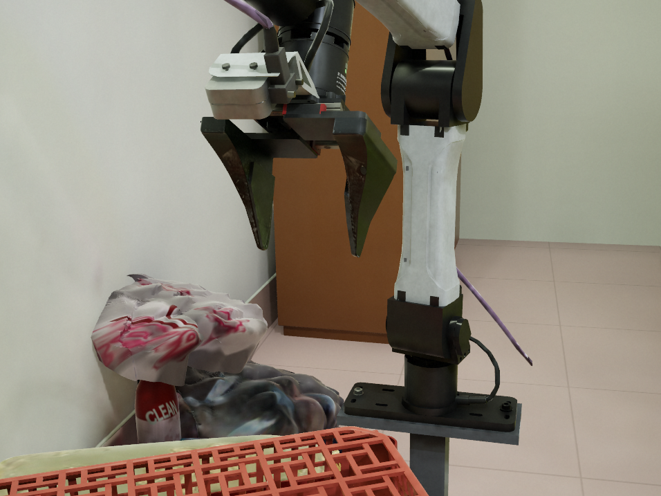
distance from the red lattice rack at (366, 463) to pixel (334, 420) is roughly 38 inches
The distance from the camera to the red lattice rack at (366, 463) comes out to 30 inches.
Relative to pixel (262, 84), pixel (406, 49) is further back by 14 inches.
